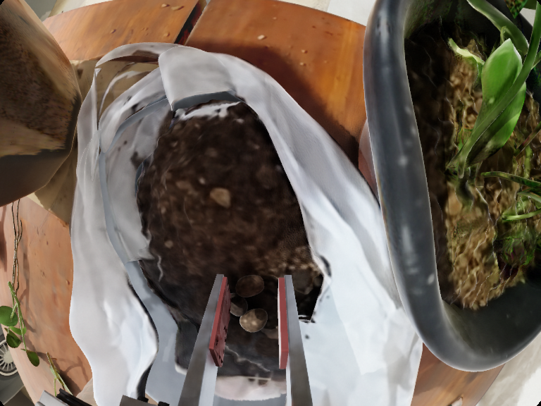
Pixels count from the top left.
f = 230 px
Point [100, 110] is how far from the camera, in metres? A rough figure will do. 0.14 m
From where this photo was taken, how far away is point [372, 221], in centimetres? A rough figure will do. 10 cm
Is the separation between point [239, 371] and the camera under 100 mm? no
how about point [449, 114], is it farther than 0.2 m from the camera no
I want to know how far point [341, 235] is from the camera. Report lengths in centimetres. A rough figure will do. 11 cm
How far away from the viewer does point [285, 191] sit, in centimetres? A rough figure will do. 12 cm
